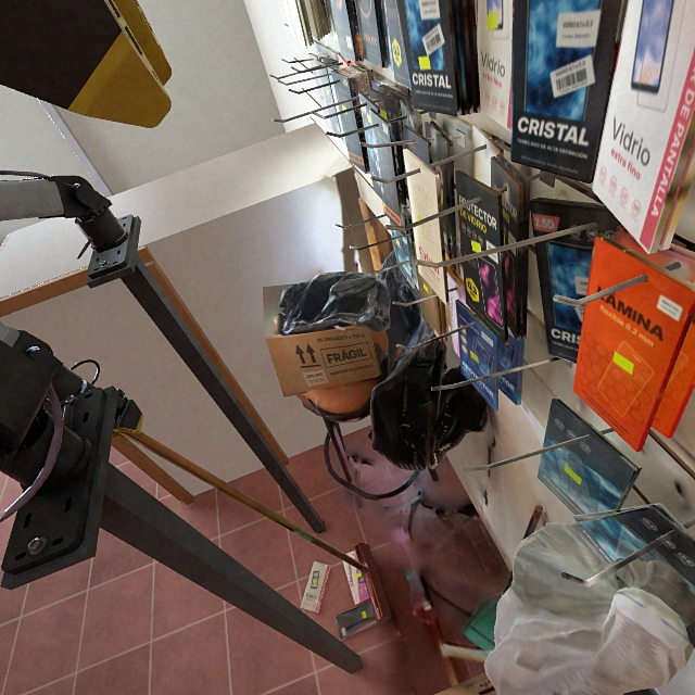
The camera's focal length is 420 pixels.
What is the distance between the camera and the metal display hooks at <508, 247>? about 348 millimeters
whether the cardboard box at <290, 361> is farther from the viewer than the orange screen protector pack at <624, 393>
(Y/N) Y
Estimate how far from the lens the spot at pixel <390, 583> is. about 1620 millimeters
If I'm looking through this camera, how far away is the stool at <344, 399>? about 1294 millimeters
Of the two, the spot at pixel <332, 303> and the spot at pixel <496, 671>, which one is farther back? the spot at pixel <332, 303>
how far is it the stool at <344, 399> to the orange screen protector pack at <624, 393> about 975 millimeters
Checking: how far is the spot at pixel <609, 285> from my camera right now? about 328 millimeters
